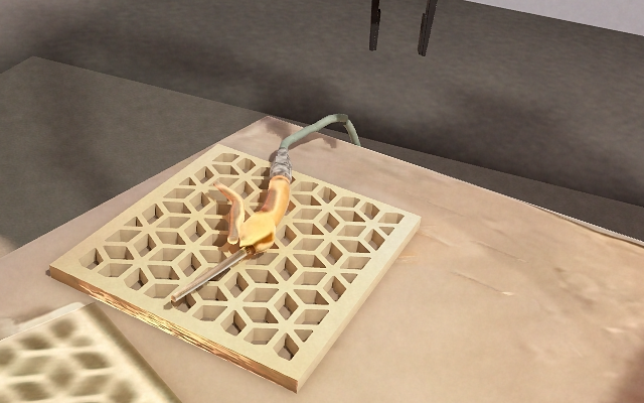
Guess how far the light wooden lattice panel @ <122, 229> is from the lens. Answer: 31.4 inches.
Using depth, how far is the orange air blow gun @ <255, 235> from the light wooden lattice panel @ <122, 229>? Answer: 5.9 inches.
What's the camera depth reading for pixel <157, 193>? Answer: 33.8 inches.
